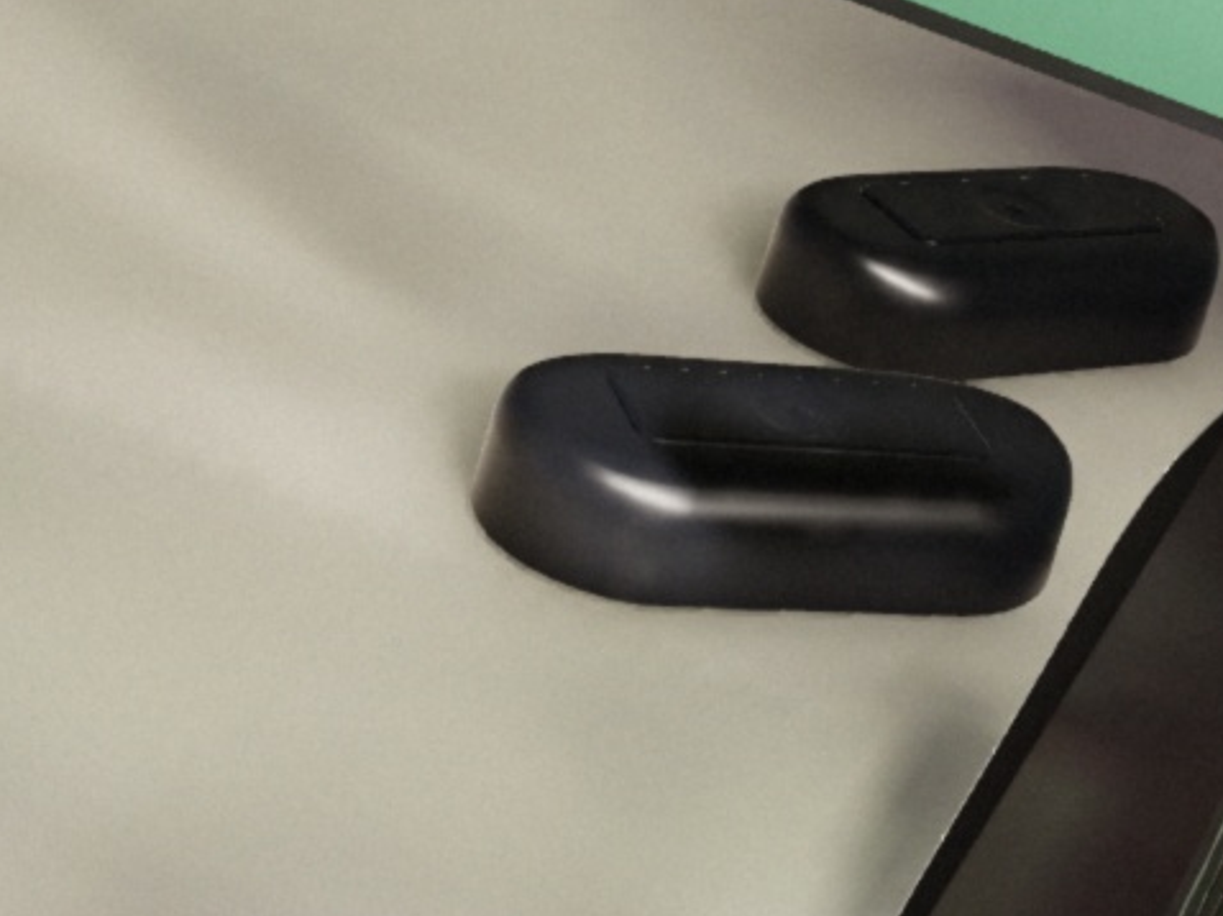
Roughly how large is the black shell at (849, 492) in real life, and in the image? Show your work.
Real span ≈ 5.5 cm
Edge pixels: (476, 468), (1069, 507)
Span in pixels = sqrt((1069 - 476)^2 + (507 - 468)^2) = 594 px
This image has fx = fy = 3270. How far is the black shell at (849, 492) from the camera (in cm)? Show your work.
Depth = focal length * real span / span in pixels = 3270 * 5.5 / 594 = 30.3 cm
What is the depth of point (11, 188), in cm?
32.9
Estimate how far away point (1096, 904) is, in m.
0.273
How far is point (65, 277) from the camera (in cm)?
31.6
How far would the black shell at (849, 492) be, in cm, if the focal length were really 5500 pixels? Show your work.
Depth = focal length * real span / span in pixels = 5500 * 5.5 / 594 = 50.9 cm
